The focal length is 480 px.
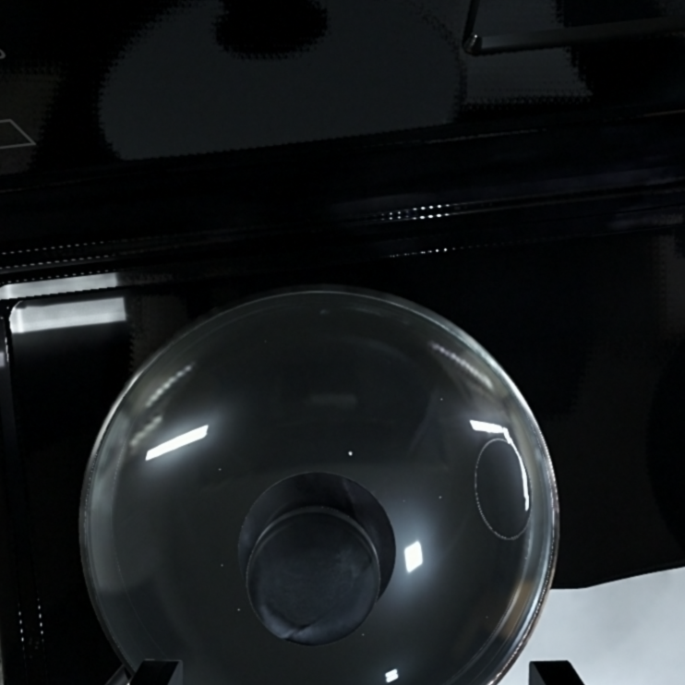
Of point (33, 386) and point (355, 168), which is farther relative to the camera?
point (33, 386)

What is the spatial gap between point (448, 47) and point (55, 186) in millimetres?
174

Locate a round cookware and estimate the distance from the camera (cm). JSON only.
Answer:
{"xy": [276, 462], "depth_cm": 17.4}

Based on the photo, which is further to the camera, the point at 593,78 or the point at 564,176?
the point at 564,176

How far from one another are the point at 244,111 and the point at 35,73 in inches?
1.82

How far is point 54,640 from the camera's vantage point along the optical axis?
0.981 ft

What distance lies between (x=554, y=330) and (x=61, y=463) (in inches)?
12.29

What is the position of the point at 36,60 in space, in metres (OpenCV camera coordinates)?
(-0.066, -0.062, 0.105)

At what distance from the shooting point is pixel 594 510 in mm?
293

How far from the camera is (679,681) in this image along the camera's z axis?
0.955ft

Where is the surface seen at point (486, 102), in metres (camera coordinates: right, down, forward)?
(0.040, -0.067, 0.131)

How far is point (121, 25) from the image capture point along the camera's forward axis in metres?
0.10

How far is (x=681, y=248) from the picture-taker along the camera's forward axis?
0.29 metres

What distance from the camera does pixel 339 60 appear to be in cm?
11.2

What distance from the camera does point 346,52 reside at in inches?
4.34

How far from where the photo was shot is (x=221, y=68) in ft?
0.37

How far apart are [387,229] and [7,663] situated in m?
0.34

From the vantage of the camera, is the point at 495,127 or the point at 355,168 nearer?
the point at 495,127
